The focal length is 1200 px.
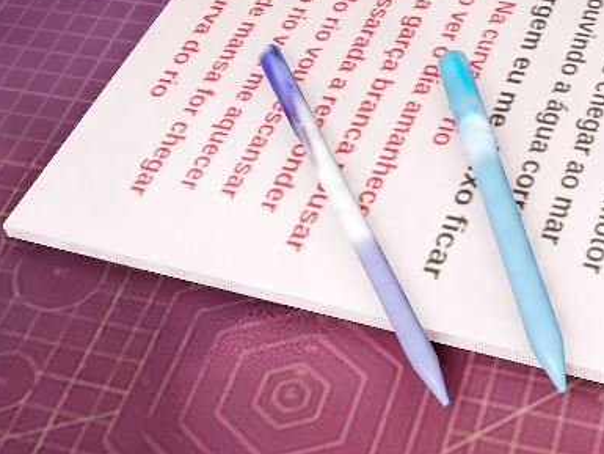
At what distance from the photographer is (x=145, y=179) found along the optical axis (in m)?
0.37

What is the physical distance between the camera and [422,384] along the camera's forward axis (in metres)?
0.32

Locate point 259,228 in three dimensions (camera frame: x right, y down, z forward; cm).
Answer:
(-1.2, 0.0, 34.8)

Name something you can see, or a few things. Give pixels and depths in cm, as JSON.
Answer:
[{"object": "light blue marker", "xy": [551, 341], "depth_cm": 29.8}, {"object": "blue-white marker", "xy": [308, 132], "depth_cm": 36.3}]

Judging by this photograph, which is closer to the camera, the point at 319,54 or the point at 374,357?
the point at 374,357

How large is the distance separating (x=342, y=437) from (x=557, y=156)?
0.11m

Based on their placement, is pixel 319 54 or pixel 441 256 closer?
pixel 441 256

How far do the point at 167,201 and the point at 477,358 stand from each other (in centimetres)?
10.6

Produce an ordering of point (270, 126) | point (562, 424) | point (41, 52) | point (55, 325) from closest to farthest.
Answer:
1. point (562, 424)
2. point (55, 325)
3. point (270, 126)
4. point (41, 52)

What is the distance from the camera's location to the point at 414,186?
35.1 centimetres

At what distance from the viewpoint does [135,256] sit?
348 millimetres

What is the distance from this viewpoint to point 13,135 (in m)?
0.40

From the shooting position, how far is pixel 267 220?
1.148 ft

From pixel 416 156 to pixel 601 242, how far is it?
6.3 cm

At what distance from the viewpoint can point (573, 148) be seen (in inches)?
13.86

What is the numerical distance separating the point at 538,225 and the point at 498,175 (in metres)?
0.02

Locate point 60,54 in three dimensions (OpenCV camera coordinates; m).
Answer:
(-0.085, -0.061, 0.424)

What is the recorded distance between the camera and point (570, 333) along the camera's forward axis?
0.31 m
